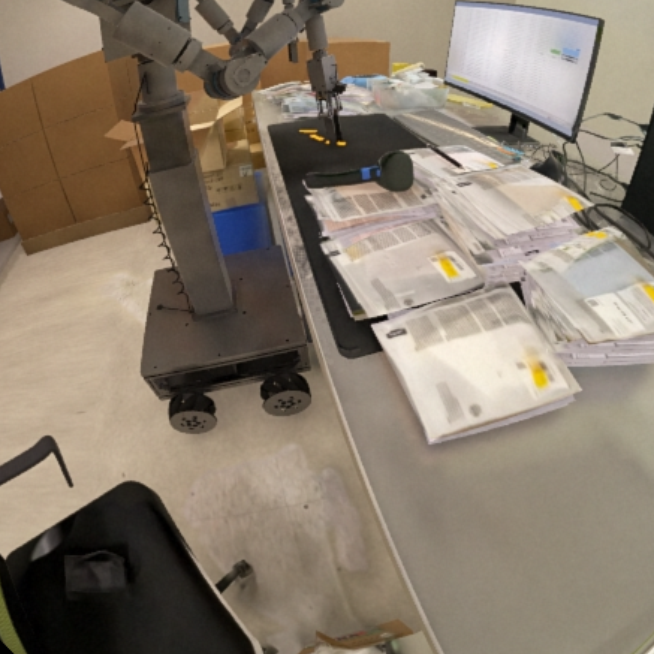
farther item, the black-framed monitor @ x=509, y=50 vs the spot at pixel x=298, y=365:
the spot at pixel x=298, y=365
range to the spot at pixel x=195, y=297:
119 centimeters
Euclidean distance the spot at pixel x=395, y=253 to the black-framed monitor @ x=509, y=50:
79 centimeters
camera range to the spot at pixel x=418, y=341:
38 centimeters
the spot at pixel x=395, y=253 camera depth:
47 centimeters
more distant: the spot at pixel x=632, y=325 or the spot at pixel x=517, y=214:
the spot at pixel x=517, y=214
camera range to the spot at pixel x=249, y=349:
116 centimeters
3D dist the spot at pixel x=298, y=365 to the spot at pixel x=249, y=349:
20 centimeters
